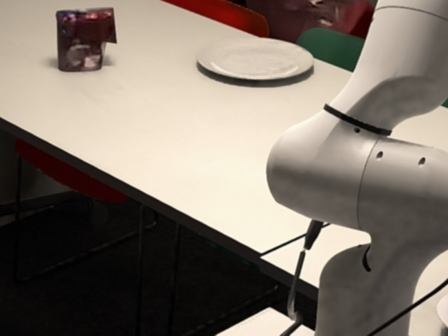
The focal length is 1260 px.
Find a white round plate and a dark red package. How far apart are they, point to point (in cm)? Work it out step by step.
White round plate: pixel (222, 59), depth ≈ 282.7 cm
Dark red package: pixel (80, 39), depth ≈ 270.6 cm
Gap across the image ≈ 30.4 cm
Depth gap = 282.7 − 270.6 = 12.1 cm
Total distance = √(gap across the image² + depth gap²) = √(30.4² + 12.1²) = 32.7 cm
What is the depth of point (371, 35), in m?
1.44
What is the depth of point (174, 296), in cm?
292.8
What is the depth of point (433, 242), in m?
1.37
